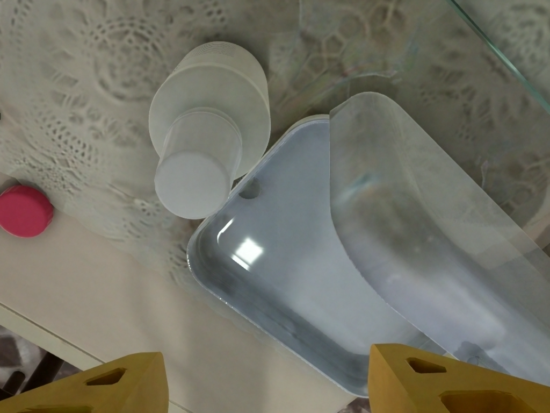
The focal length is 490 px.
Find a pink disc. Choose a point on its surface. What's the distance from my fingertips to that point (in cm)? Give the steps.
Where the fingertips would meet: pixel (264, 368), depth ~ 9.6 cm
Pink disc: pixel (29, 208), depth ~ 25.8 cm
Ahead = object depth - fingertip depth = 25.8 - 9.6 = 16.2 cm
Right of the fingertips ~ -12.6 cm
Down from the fingertips ~ -3.0 cm
Distance = sqrt(ahead**2 + right**2 + down**2) = sqrt(16.2**2 + (-12.6)**2 + (-3.0)**2) = 20.7 cm
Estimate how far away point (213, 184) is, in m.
0.130
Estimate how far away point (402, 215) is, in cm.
12.4
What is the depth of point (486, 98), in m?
0.249
